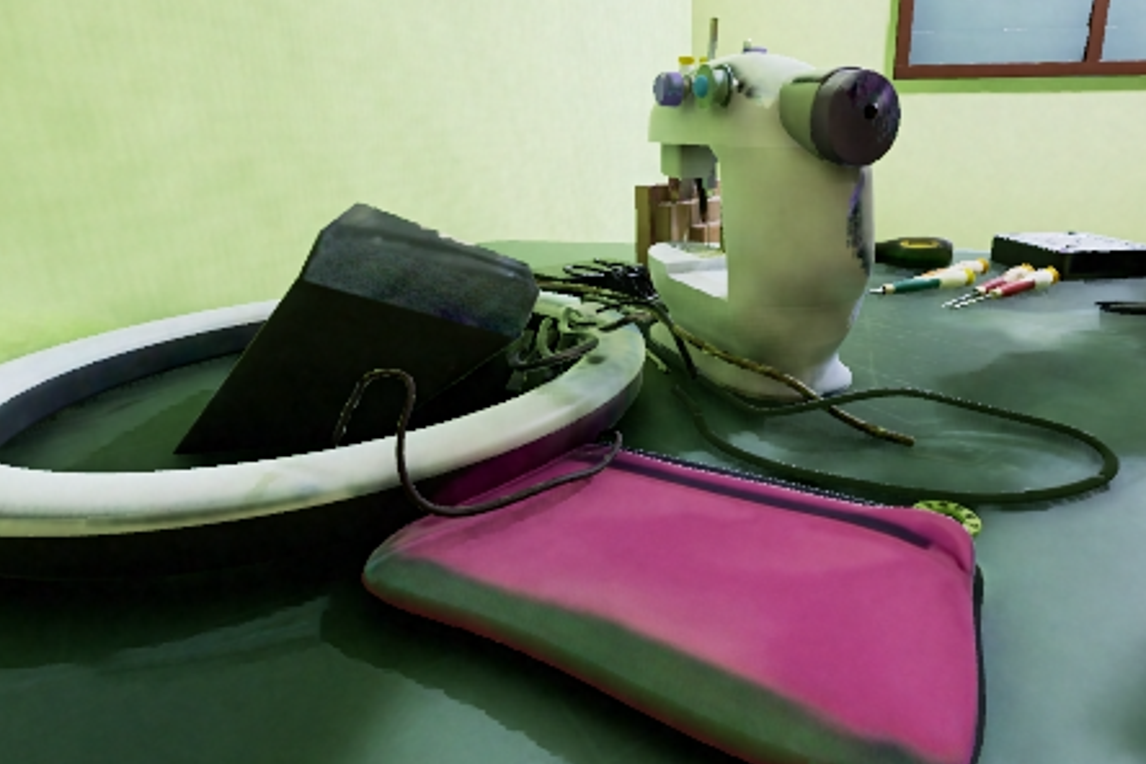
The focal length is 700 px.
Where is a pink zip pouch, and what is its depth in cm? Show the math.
Location: (876, 615)
Opposite edges: (369, 559), (982, 663)
Span in the image = sqrt((982 - 369)**2 + (663 - 559)**2) = 622 px
True span ~ 15.7 cm
Distance from the camera = focal length * true span / span in the image = 700 * 15.7 / 622 = 17.7 cm
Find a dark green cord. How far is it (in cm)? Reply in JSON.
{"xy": [979, 499], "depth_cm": 24.4}
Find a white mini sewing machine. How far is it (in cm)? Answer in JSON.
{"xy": [788, 220], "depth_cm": 31.1}
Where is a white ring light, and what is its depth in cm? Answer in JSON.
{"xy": [225, 509], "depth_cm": 18.8}
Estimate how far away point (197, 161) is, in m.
0.43
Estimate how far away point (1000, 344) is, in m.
0.43
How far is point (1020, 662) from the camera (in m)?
0.17
